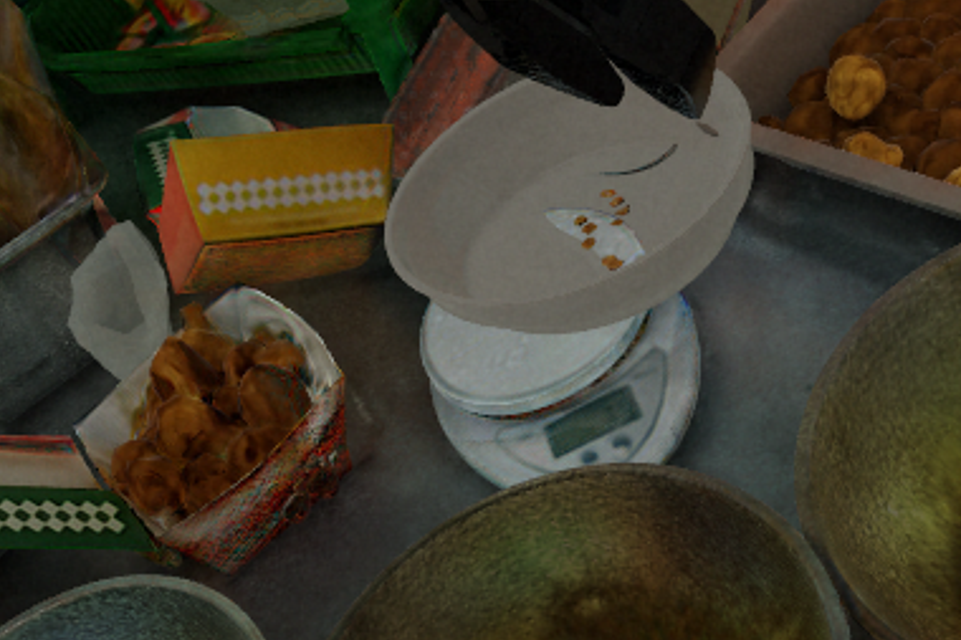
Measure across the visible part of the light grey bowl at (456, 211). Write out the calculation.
Actual size ≈ 16.5 cm
Edge pixels: (384, 240), (753, 164)
Size in pixels = √((753 − 384)² + (240 − 164)²) = 377 px
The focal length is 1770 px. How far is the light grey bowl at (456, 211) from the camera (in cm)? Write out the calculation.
Distance from the camera = focal length × actual size ÷ size in pixels = 1770 × 16.5 ÷ 377 = 77.5 cm
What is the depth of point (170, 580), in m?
0.69
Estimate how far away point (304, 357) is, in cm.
82.8
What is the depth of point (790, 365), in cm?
73.8
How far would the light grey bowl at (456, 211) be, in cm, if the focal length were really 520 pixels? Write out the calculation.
Distance from the camera = focal length × actual size ÷ size in pixels = 520 × 16.5 ÷ 377 = 22.8 cm
